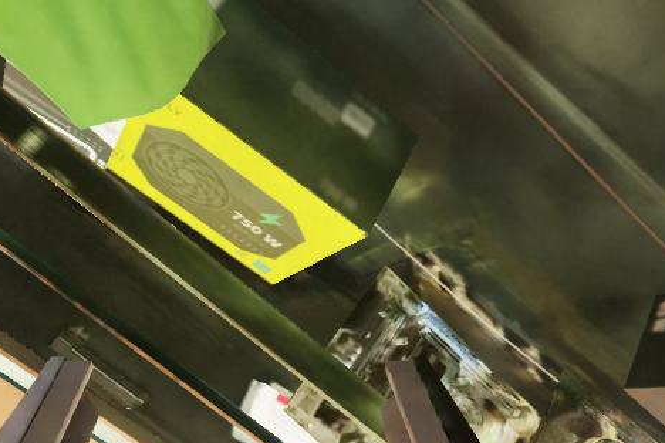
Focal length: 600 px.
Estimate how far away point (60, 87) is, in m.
0.28
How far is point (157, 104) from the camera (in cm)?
30.1
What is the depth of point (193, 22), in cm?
30.7
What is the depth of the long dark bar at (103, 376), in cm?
73.2
